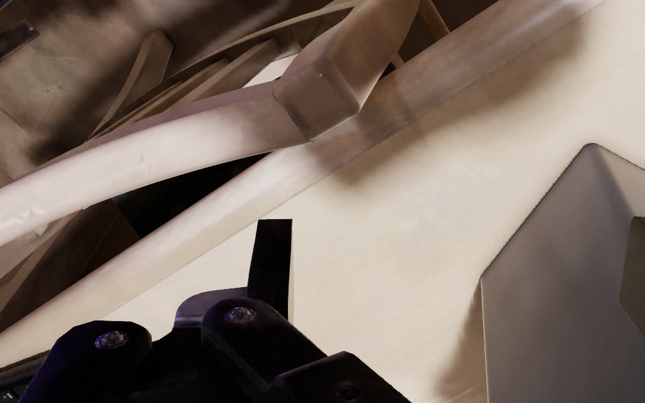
Q1. distance camera the surface at x=235, y=133
[inches] Round it. Number only.
A1. 14

Q2. In this picture, how far from the camera is the surface at x=71, y=78 (inches)? Round it. Number only.
A2. 51

Q3. Quick one: the surface at x=61, y=219 nearer the lens than the surface at x=430, y=264? True or false?
A3. false

